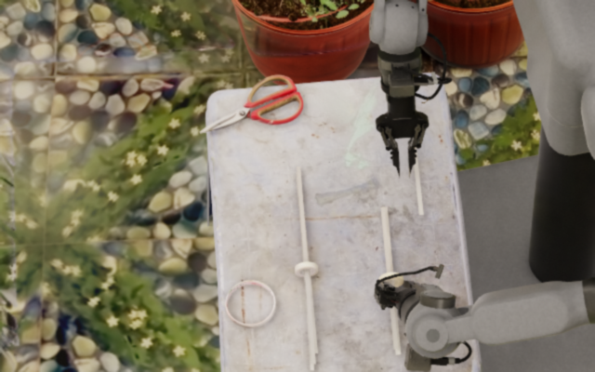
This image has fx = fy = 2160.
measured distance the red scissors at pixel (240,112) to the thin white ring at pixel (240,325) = 0.43 m
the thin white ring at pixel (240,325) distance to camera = 3.76 m
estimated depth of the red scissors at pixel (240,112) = 3.97 m
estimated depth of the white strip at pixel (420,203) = 3.87 m
